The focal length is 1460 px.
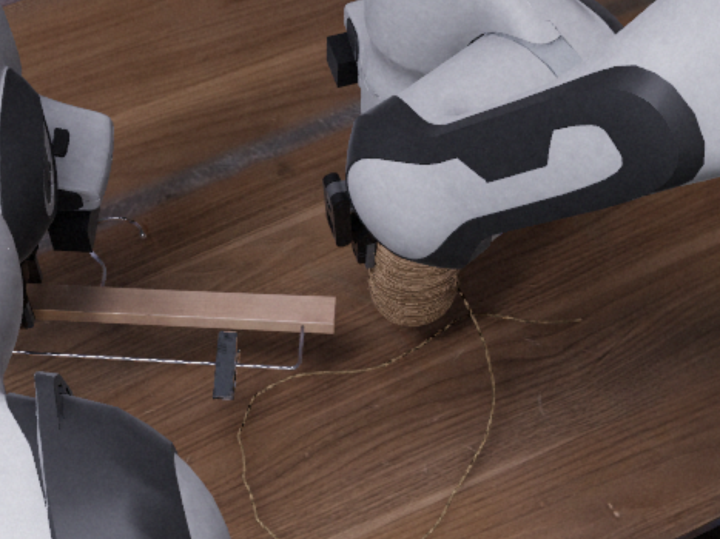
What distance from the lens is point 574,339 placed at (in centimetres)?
119.3

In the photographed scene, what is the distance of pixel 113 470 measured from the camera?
435 millimetres

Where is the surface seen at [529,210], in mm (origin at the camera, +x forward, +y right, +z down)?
(705, 82, -29)

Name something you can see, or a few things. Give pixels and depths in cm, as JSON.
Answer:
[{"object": "wooden bar", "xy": [269, 314], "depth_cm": 106.8}]

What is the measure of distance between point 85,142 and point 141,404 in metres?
0.31

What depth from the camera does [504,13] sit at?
0.79 meters

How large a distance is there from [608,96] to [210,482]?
0.59 meters

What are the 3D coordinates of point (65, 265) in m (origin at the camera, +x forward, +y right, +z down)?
(1.224, -0.248, -0.003)

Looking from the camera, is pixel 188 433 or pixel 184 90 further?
pixel 184 90

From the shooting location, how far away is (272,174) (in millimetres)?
1276

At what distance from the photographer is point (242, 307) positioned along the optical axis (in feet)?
3.52

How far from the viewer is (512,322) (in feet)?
3.94

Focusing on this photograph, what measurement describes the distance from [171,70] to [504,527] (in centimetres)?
52.7

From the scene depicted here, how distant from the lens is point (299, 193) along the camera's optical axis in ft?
4.16

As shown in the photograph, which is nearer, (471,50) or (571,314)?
(471,50)

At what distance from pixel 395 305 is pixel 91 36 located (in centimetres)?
45.1

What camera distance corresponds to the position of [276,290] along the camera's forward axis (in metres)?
1.21

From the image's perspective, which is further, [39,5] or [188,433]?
[39,5]
